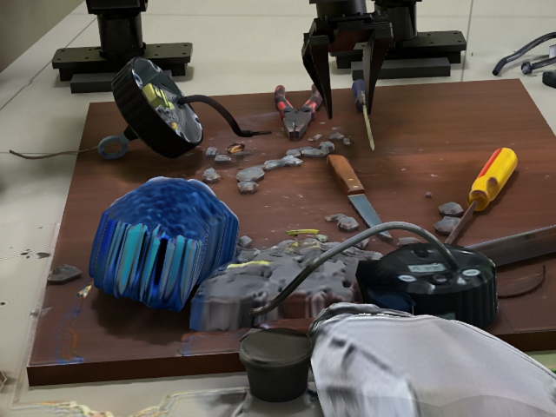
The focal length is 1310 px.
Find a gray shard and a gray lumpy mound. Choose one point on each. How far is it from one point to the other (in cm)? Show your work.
Gray shard: at (62, 276), depth ≈ 128.8 cm
Gray lumpy mound: at (226, 297), depth ≈ 121.1 cm
Offset in the image plane ≈ 16.7 cm
Depth offset = 128.8 − 121.1 = 7.7 cm
Distance = √(offset in the image plane² + depth offset²) = √(16.7² + 7.7²) = 18.4 cm
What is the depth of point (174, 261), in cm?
119.1
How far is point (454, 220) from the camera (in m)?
1.375
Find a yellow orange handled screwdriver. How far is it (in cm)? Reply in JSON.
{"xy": [502, 168], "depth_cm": 145.6}
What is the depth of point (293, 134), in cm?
161.5
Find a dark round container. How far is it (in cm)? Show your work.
Location: (279, 377)
Edge pixels: (275, 327), (275, 402)
Apparent span = 402 − 327 = 75 px
Real span ≈ 6.8 cm
Depth = focal length × real span ÷ apparent span = 1310 × 6.8 ÷ 75 = 118.8 cm
